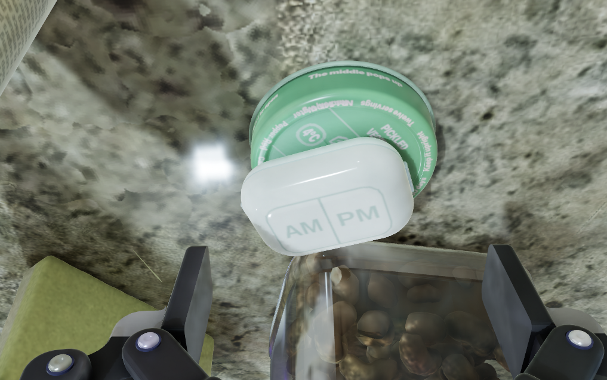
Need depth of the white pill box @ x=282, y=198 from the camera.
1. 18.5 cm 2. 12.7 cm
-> 1
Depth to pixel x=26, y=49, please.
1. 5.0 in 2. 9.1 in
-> 1
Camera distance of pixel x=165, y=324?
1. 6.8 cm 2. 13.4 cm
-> 2
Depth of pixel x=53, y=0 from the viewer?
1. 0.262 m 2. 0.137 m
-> 2
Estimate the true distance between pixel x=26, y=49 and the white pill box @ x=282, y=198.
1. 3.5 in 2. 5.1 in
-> 1
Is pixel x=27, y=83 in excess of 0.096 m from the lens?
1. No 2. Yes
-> 2
